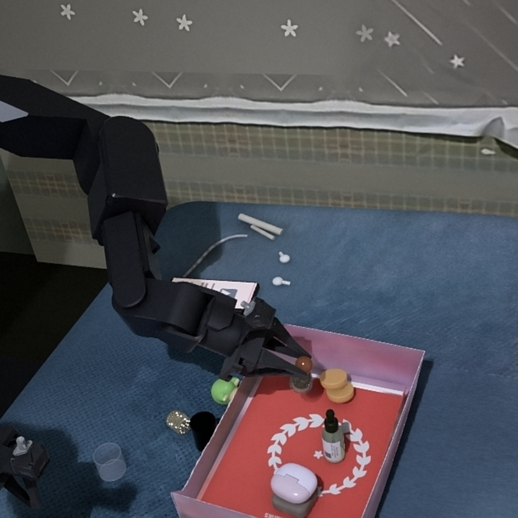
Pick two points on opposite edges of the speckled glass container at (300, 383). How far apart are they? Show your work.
Real size ~ 3.1 cm
Edge pixels: (290, 386), (312, 381)
Size in pixels = sqrt((312 - 290)**2 + (386 - 381)**2) = 23 px
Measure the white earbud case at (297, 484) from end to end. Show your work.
Real size ~ 5.3 cm
Edge pixels: (274, 473), (313, 492)
Size in pixels = sqrt((313 - 274)**2 + (492 - 473)**2) = 43 px
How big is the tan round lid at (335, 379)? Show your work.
Real size ~ 3.8 cm
Edge pixels: (319, 379), (347, 379)
Size in pixels = 347 - 319 = 28 px
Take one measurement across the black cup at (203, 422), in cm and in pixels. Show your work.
Real size ~ 4.4 cm
Edge pixels: (194, 441), (209, 412)
Size in pixels = sqrt((209 - 194)**2 + (441 - 412)**2) = 33 px
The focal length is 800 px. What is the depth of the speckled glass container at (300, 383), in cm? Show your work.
Depth = focal length * real size / size in pixels = 800 * 3.1 / 23 = 107.8 cm
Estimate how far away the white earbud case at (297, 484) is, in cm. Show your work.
Depth = focal length * real size / size in pixels = 800 * 5.3 / 43 = 98.6 cm
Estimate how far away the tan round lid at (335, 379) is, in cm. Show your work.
Depth = focal length * real size / size in pixels = 800 * 3.8 / 28 = 108.6 cm
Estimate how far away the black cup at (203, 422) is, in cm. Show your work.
Depth = focal length * real size / size in pixels = 800 * 4.4 / 33 = 106.7 cm
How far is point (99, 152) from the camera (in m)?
1.115
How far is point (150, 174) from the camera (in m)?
1.109
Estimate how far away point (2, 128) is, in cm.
112.1
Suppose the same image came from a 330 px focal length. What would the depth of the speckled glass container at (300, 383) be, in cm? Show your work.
Depth = focal length * real size / size in pixels = 330 * 3.1 / 23 = 44.5 cm
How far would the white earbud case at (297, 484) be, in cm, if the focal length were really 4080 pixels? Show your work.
Depth = focal length * real size / size in pixels = 4080 * 5.3 / 43 = 502.9 cm
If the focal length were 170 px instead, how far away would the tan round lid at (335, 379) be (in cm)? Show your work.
Depth = focal length * real size / size in pixels = 170 * 3.8 / 28 = 23.1 cm
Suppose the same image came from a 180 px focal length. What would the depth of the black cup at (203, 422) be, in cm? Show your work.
Depth = focal length * real size / size in pixels = 180 * 4.4 / 33 = 24.0 cm
